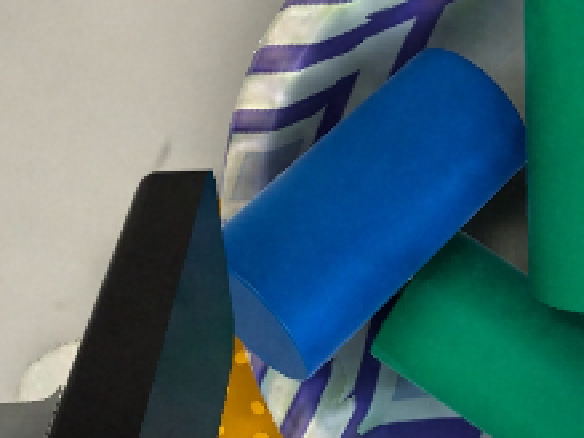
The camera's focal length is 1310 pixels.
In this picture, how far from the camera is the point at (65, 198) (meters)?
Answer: approx. 0.292 m
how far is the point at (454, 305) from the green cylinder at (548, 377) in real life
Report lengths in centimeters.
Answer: approx. 2.1 cm
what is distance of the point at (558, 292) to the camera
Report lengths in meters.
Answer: approx. 0.228 m
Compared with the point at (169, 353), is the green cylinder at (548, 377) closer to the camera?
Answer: no
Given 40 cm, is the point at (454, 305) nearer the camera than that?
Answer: yes
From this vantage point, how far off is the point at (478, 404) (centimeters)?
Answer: approx. 23.9 cm
